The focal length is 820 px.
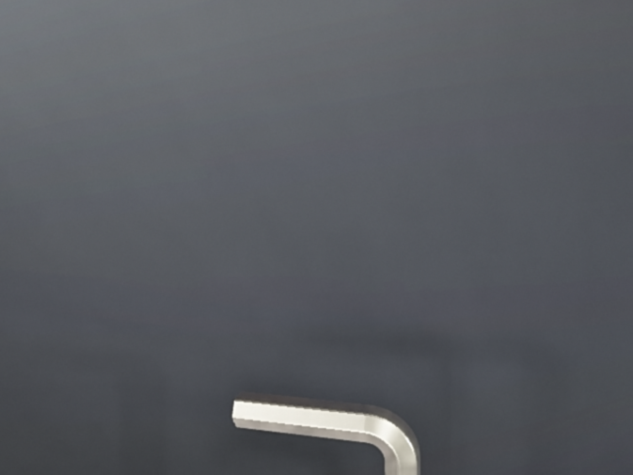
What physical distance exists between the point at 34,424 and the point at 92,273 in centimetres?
4.3

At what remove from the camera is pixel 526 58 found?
0.475 feet

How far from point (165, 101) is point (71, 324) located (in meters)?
0.055

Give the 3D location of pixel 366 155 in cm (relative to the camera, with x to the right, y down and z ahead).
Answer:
(0.9, -1.5, 15.5)

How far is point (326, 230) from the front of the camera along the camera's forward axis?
162 mm

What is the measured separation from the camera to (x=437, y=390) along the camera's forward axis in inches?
6.71

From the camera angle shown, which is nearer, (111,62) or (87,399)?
(111,62)

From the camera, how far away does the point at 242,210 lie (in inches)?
6.43

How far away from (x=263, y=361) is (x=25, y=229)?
0.056 meters

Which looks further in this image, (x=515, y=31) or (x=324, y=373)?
(x=324, y=373)

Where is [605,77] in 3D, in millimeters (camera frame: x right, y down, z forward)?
(51, -28, 144)

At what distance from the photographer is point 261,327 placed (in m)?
0.172

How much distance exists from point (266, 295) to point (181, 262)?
0.019m

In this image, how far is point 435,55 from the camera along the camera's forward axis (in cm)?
14.7

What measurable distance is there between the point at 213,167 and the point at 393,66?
40 millimetres

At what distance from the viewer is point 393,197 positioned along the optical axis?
0.516ft

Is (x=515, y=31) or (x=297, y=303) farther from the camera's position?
(x=297, y=303)

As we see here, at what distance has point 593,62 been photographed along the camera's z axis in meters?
0.143

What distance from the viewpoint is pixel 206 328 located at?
0.571 feet

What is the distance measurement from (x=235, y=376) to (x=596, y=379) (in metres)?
0.075

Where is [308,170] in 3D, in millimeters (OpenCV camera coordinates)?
(-2, -13, 158)
